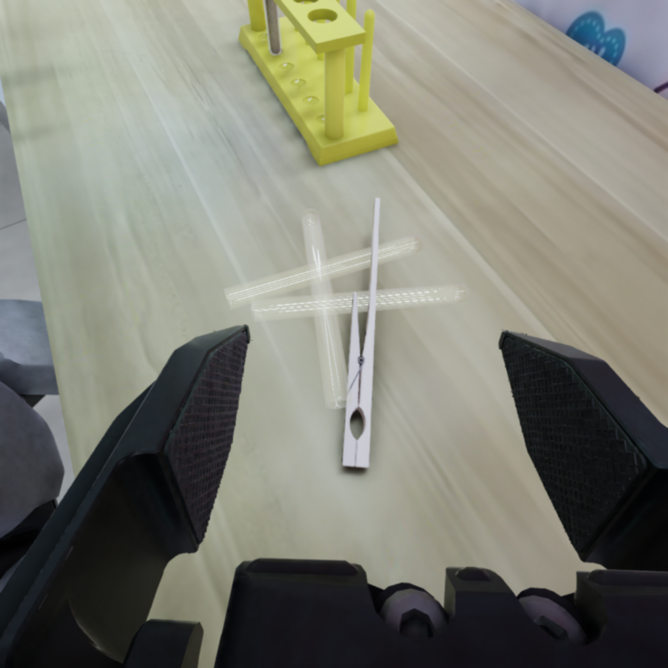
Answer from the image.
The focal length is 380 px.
Relative to the end effector, the yellow test tube rack seen at column 335, row 121 falls on the left.
The distance from the fingertips to the clear test tube seen at column 334, row 389 is one hundred six millimetres.
Point column 185, row 266 is positioned to the gripper's left.
